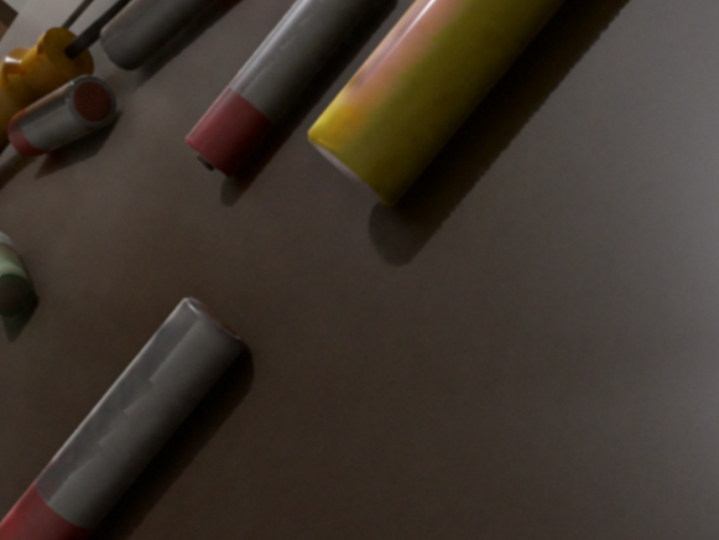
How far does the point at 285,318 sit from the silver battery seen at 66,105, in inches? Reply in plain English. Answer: The real-world distance between the silver battery seen at 66,105 and the point at 285,318 is approximately 6.1 inches.
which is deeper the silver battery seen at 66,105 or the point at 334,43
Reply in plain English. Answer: Comparing how far the silver battery seen at 66,105 and the point at 334,43 are from the camera, the farther is the silver battery seen at 66,105.
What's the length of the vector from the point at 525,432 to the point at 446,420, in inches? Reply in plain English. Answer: The distance of the point at 525,432 from the point at 446,420 is about 0.4 inches.
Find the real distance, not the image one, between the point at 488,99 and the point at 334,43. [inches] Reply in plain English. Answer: From the point at 488,99 to the point at 334,43 it is 2.1 inches.
